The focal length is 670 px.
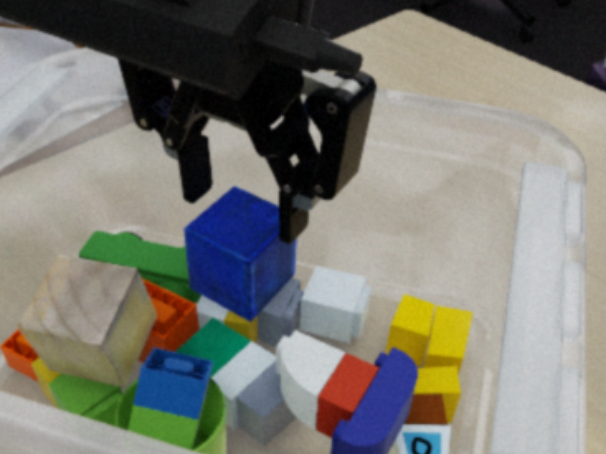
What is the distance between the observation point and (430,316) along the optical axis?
416 mm

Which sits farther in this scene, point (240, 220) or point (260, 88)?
point (240, 220)

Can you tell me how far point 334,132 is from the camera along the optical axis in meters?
0.306

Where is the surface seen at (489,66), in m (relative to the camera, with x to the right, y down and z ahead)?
(0.195, -0.167, 0.726)

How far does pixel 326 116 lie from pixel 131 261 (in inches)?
7.91

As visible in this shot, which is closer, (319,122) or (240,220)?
(319,122)

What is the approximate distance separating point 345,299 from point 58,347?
0.176 meters

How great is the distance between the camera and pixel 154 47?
209 millimetres

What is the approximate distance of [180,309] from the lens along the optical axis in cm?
41.7

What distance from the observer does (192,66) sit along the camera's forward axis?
8.03 inches

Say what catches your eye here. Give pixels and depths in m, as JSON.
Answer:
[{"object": "blue block", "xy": [243, 222], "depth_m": 0.397}, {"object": "natural wood block", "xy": [98, 337], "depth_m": 0.332}, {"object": "white sail brick", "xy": [294, 365], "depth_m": 0.345}]

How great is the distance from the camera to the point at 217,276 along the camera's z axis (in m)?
0.399

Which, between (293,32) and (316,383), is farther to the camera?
(316,383)

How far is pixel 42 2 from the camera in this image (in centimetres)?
22.6

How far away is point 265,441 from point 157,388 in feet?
0.302

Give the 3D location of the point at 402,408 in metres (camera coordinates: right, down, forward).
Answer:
(0.048, 0.089, 0.329)

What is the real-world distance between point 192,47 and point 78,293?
19.4 cm

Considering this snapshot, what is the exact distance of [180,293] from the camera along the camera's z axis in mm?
432
